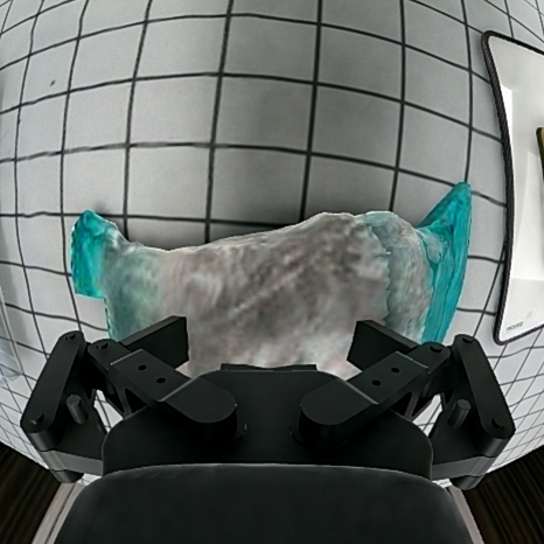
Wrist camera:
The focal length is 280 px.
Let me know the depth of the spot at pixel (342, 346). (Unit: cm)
12cm
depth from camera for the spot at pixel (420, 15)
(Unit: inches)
4in
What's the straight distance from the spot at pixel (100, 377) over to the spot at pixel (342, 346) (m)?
0.10m
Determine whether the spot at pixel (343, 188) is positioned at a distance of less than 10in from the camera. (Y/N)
Y
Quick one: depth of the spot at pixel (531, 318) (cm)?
16cm
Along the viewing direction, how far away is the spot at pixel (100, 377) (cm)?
9cm
